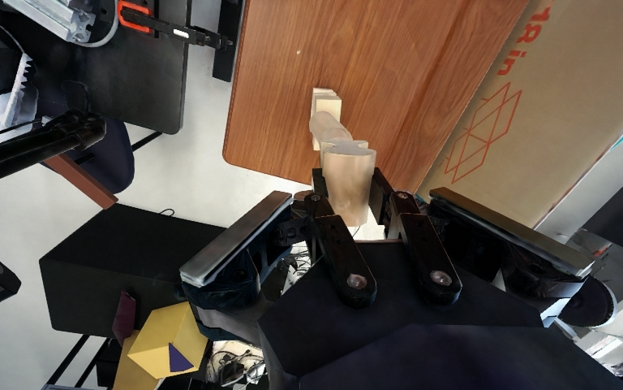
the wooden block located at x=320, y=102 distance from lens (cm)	28.7
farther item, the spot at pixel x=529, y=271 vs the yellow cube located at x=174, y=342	yellow cube located at x=174, y=342
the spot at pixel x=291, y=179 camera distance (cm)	43.2
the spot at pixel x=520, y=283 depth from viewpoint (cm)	8.5
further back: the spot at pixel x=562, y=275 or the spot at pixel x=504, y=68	spot at pixel x=504, y=68
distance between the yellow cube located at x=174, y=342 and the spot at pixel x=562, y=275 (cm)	113.7
